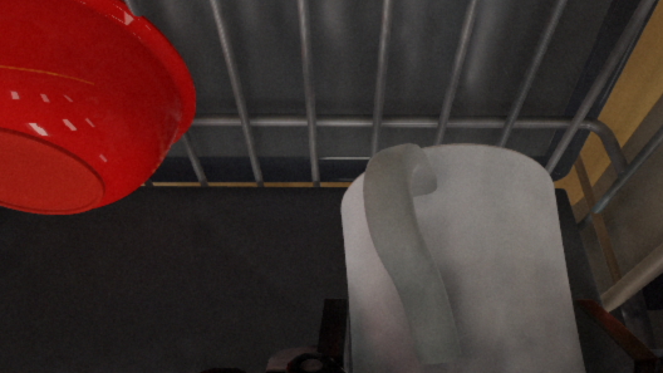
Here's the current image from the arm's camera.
Which is further into the scene, point (x=199, y=295) or point (x=540, y=212)?
point (x=199, y=295)
Would you say point (x=191, y=335) or point (x=40, y=30) is farther from the camera?
point (x=191, y=335)
Is point (x=564, y=290) nearer to the camera than point (x=571, y=266), or the other way round?
point (x=564, y=290)
